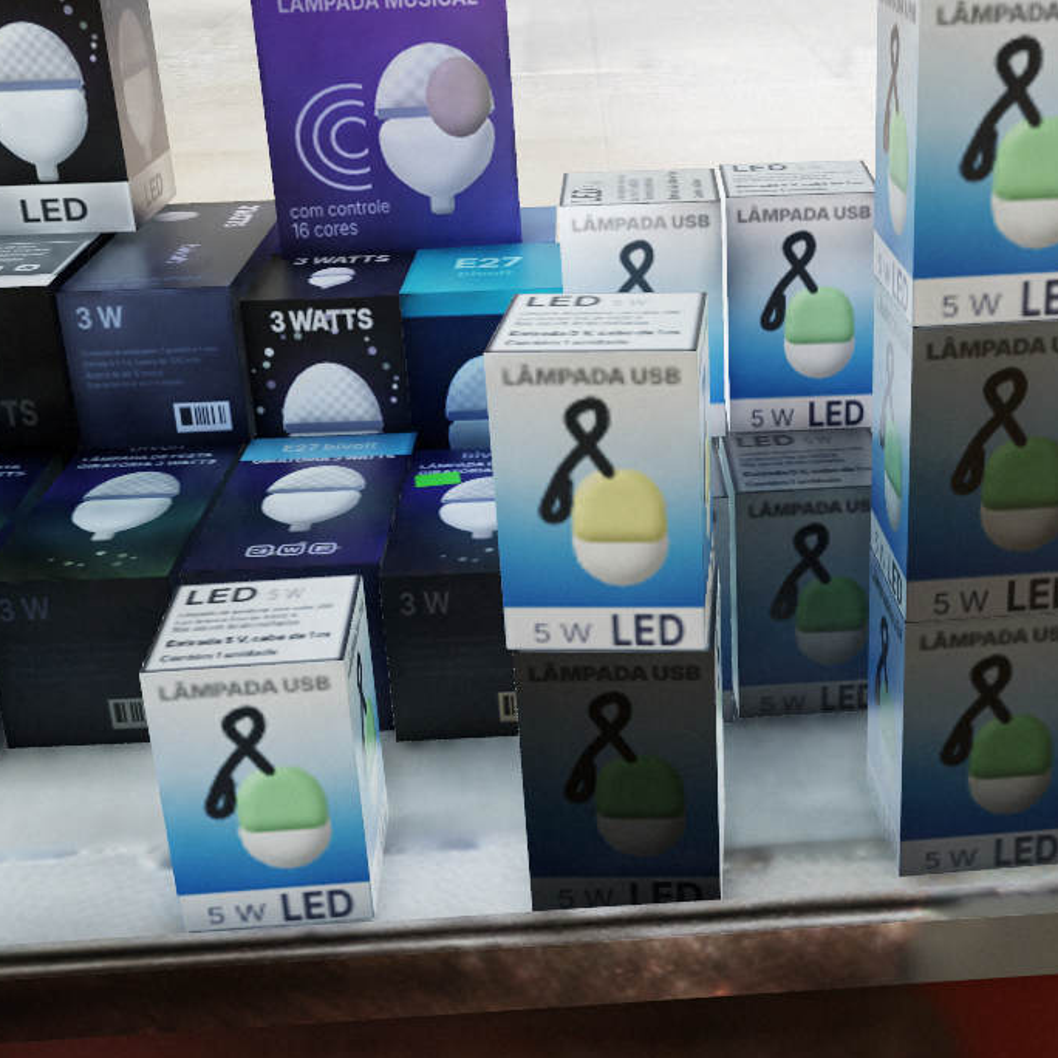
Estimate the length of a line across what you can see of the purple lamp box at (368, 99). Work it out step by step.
Physical size ≈ 11.0 cm
Opposite edges: (263, 106), (511, 90)
Apparent size = sqrt((511 - 263)^2 + (106 - 90)^2) = 249 px
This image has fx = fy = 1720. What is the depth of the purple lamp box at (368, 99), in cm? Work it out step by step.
Distance from the camera = focal length * physical size / apparent size = 1720 * 11.0 / 249 = 76.0 cm
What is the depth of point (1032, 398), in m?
0.504
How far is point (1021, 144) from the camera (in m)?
0.474
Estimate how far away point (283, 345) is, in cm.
74.0
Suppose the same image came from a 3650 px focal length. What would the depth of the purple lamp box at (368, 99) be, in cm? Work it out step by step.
Distance from the camera = focal length * physical size / apparent size = 3650 * 11.0 / 249 = 161.2 cm
